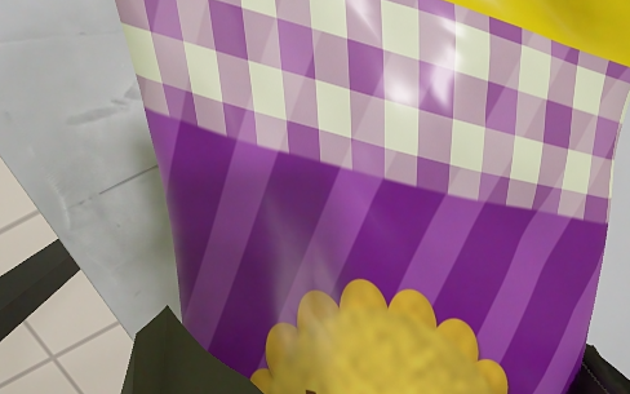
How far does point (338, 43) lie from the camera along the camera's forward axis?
78 millimetres

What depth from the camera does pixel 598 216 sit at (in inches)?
3.53

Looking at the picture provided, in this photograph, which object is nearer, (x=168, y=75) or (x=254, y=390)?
(x=254, y=390)

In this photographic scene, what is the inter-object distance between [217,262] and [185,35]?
0.131 feet

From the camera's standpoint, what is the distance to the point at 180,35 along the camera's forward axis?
0.083 meters

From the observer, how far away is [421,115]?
0.079m

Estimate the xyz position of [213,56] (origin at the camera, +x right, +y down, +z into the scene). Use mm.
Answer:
(-17, -23, 82)

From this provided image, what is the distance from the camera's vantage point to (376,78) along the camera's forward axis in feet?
0.257

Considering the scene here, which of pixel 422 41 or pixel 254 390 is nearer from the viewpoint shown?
pixel 254 390

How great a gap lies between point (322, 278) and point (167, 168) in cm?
3.5

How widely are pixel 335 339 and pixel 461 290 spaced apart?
25 millimetres

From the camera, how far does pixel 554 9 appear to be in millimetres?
83

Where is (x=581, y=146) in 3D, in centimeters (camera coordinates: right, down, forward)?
(4.8, -0.9, 8.6)

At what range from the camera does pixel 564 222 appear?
89mm

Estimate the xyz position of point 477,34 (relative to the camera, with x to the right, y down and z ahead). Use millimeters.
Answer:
(26, -26, 78)

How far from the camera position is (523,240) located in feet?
0.290

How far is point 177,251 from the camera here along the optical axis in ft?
0.318

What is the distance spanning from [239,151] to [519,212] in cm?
5.1

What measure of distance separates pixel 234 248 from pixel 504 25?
6.0 cm

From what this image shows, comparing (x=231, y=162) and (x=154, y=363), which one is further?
(x=231, y=162)
